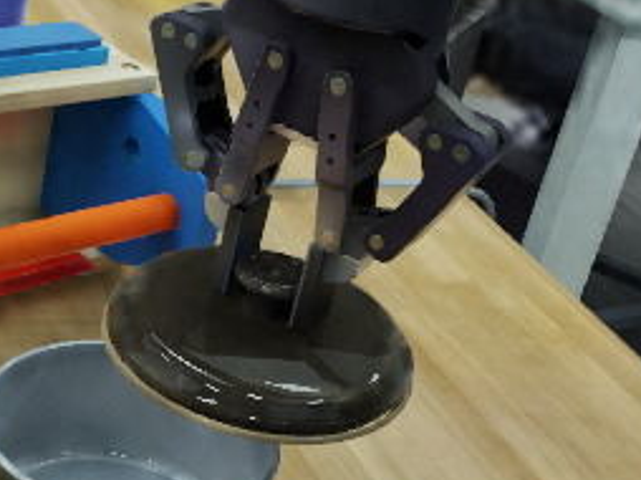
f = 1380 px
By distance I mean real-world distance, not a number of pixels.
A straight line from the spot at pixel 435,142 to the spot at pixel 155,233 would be 310 mm long.
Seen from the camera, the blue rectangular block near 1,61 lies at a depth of 683 mm.
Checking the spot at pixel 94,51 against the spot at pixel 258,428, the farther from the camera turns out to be the spot at pixel 94,51.
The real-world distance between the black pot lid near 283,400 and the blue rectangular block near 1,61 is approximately 284 mm.
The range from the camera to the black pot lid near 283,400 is 489 mm.
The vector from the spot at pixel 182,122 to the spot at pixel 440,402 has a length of 294 mm.
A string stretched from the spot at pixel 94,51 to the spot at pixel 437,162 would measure 315 mm.
